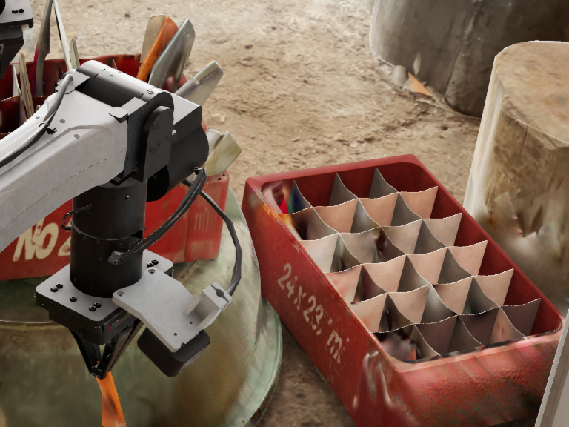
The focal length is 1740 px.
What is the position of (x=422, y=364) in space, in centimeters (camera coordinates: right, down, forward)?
(14.7, 16.0, 184.7)

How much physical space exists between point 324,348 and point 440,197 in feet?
0.94

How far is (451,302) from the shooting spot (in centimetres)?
200.7

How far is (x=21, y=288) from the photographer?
5.901 ft

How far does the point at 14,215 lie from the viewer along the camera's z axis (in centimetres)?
117.1

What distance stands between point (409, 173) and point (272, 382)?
0.37m

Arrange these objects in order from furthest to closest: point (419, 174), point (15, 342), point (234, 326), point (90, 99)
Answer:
1. point (419, 174)
2. point (234, 326)
3. point (15, 342)
4. point (90, 99)

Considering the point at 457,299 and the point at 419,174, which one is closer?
the point at 457,299

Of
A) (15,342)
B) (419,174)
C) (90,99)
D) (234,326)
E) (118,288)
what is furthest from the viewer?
(419,174)

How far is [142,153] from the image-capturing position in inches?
50.40

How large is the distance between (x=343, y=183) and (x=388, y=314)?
25.1 centimetres

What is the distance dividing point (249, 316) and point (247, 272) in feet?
0.16

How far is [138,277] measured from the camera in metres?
1.38

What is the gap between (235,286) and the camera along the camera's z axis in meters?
1.42

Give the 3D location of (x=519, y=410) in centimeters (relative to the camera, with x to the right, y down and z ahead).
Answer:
(26.6, 22.3, 197.1)

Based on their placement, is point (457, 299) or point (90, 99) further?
point (457, 299)

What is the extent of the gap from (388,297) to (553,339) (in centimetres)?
18.7

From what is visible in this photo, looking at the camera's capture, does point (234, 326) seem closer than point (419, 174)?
Yes

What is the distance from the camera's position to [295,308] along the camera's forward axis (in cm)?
201.4

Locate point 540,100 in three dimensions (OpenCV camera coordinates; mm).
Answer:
(300, -133, 2041)

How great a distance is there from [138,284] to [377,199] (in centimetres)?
77.8

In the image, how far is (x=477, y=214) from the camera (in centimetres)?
210.4

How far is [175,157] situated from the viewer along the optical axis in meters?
1.36
